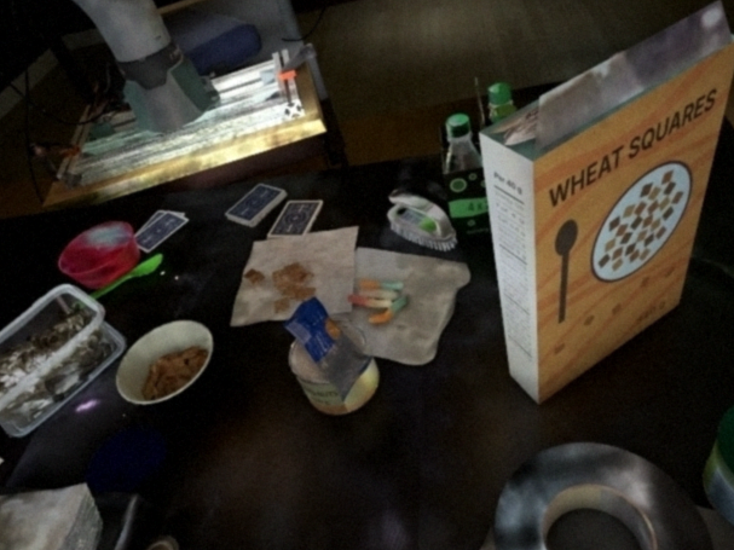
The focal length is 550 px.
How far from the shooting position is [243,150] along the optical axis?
3.678 ft

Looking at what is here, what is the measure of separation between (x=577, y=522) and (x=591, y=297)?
19.1cm

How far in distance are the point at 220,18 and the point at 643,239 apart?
1291mm

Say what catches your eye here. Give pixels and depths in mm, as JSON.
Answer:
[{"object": "orange cereal box", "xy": [623, 196], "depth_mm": 423}, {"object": "pink bowl", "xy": [113, 243], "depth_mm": 918}, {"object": "serviette", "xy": [429, 279], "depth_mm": 702}]

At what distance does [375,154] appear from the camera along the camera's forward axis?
233.7 cm

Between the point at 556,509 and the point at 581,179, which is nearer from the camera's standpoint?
the point at 581,179

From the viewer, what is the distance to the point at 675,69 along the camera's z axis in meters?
0.378

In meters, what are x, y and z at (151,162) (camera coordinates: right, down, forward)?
(-0.440, -0.230, 1.135)

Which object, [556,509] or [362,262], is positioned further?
[362,262]

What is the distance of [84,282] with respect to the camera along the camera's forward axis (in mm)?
839

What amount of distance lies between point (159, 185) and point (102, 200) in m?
0.116

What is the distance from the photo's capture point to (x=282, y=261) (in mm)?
793

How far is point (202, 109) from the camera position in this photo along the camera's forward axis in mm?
1127

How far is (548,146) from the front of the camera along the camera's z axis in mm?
355

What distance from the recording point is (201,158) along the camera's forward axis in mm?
1116

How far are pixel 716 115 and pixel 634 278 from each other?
0.151m

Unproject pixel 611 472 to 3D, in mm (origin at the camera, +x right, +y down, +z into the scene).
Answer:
(197, 159, 442)

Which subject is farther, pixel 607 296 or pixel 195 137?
pixel 195 137
